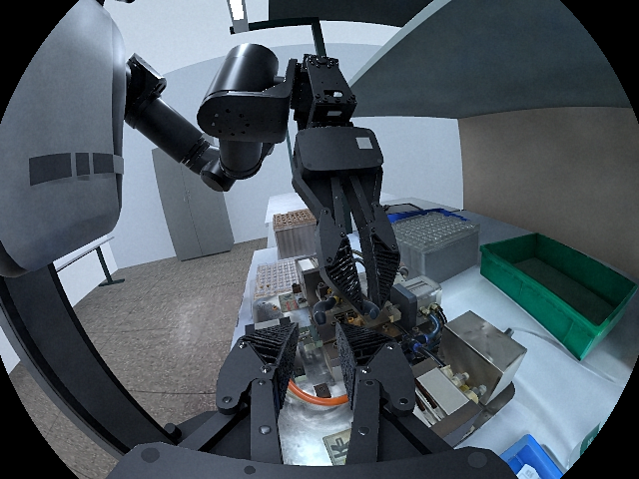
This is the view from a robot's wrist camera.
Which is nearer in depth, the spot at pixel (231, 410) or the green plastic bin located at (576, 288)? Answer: The spot at pixel (231, 410).
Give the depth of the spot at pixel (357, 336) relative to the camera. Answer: Depth: 120 mm.
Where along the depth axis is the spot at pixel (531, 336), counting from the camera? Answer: About 274 mm.
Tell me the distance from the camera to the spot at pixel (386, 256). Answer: 201 mm or so.
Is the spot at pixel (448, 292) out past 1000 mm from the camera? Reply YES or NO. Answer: NO
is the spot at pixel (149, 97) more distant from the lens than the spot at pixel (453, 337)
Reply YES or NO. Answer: YES
